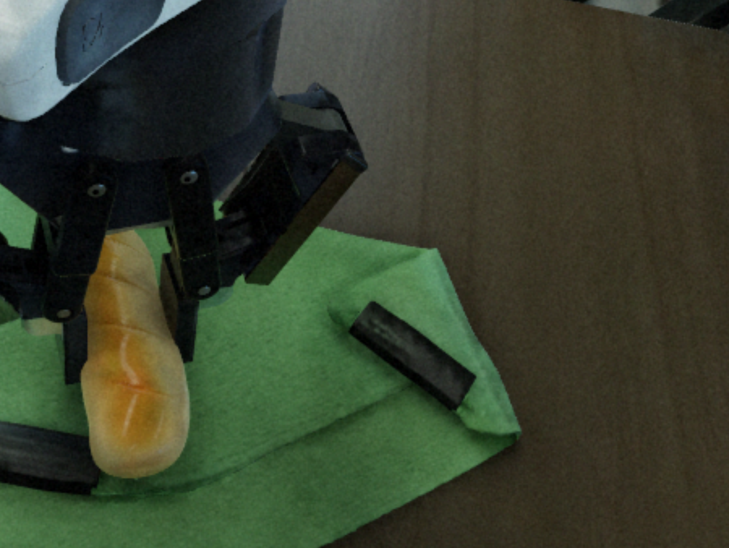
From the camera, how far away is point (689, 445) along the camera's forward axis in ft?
1.394

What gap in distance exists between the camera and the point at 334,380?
414 millimetres

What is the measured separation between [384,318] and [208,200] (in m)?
0.120

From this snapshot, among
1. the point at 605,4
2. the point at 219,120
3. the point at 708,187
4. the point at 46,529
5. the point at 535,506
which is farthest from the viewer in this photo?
the point at 605,4

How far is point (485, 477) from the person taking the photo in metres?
0.401

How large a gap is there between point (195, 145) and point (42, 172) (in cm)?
5.2

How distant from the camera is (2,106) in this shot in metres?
0.189

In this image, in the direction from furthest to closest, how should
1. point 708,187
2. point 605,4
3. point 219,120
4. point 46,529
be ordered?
point 605,4
point 708,187
point 46,529
point 219,120

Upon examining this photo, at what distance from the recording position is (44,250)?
34.9cm

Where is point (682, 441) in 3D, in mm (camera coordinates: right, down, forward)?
(119, 62, 425)

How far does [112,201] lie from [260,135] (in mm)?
44

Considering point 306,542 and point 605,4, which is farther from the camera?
point 605,4

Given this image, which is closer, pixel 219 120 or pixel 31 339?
pixel 219 120

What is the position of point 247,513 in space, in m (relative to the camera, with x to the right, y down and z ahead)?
(-0.038, 0.078, 0.373)

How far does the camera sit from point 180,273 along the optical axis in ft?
1.151

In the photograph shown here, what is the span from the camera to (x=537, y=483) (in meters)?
0.403

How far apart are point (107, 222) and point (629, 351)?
8.90 inches

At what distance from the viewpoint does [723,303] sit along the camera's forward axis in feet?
1.558

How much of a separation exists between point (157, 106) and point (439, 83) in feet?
0.960

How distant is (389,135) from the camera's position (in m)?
0.507

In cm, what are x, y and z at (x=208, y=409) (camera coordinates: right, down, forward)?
(-5.4, 4.7, 39.5)

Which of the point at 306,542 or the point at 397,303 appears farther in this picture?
the point at 397,303

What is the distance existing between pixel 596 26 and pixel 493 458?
275 mm
